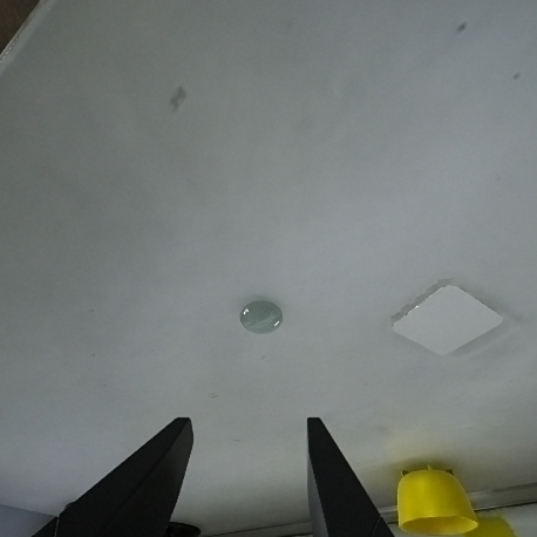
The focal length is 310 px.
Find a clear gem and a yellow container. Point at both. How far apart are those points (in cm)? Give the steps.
Clear gem: pixel (258, 319), depth ≈ 12.8 cm
Yellow container: pixel (433, 491), depth ≈ 23.6 cm
Offset across the image ≈ 19.5 cm
Depth offset = 23.6 − 12.8 = 10.8 cm
Total distance = √(offset across the image² + depth offset²) = √(19.5² + 10.8²) = 22.3 cm
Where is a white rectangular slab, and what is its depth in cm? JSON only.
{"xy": [455, 321], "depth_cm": 13.9}
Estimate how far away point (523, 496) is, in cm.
28.7
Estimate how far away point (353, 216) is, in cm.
10.7
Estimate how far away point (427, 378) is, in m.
0.173
